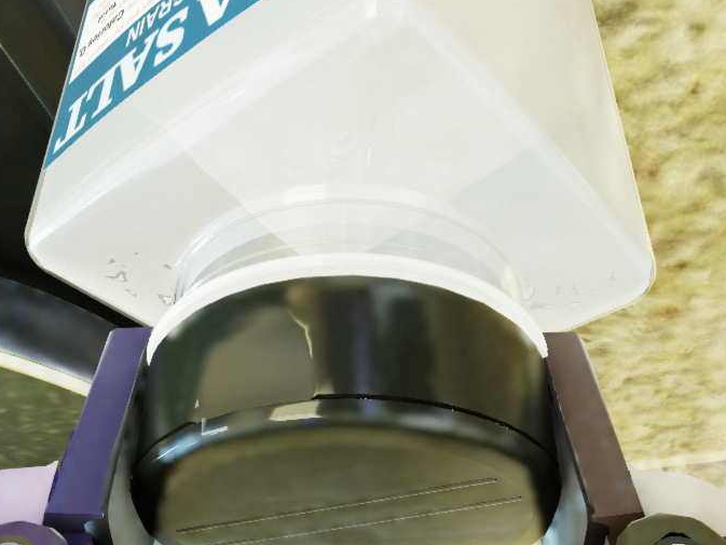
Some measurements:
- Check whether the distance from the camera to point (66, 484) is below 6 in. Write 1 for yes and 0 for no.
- 1
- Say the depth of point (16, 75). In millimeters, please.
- 238 mm or so.
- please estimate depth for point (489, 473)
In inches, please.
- Looks like 4.0 in.
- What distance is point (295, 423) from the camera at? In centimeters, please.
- About 9.3 cm from the camera.
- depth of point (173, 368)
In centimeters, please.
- Close to 10.6 cm.
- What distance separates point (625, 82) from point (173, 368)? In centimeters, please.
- Straight line: 24.1 cm.
